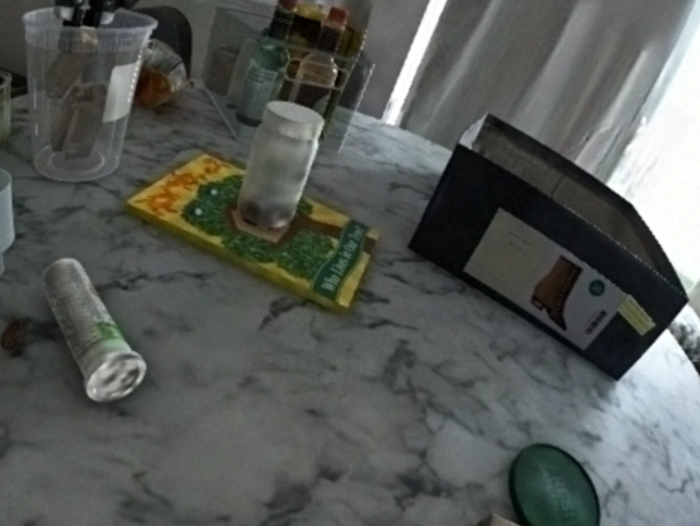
Is the distance from the camera to the clear plastic bin at pixel <242, 91> smaller than the distance from the camera to the translucent large tub at pixel <90, 88>?
A. Yes
B. No
B
Is the distance from the camera to the green round lid at pixel <555, 504> smaller than the distance from the camera to the white jar at pixel <261, 184>?
A. No
B. Yes
B
Is the distance from the camera to the spot at <63, 455> smaller than the distance from the camera to the spot at <263, 150>?
A. Yes
B. No
A
Is the distance from the camera to the dark open box at pixel <623, 301> smaller than the distance from the camera to the spot at <267, 135>?
A. Yes
B. No
B
Is the distance from the camera to the yellow picture book at pixel <302, 247> smaller than the distance from the camera to the spot at <206, 434>?
A. Yes
B. No
B
